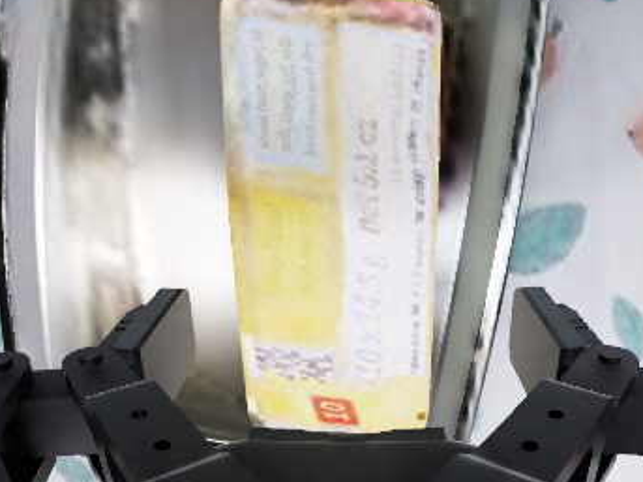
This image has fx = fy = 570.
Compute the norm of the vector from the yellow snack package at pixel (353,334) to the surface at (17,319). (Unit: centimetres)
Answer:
Approx. 14.6 centimetres
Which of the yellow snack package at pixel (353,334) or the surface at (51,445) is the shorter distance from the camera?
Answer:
The surface at (51,445)
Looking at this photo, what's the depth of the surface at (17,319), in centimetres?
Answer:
Approx. 22.6 centimetres
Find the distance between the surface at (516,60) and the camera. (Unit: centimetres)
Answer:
Approx. 18.6 centimetres
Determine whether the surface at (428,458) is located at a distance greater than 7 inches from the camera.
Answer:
No
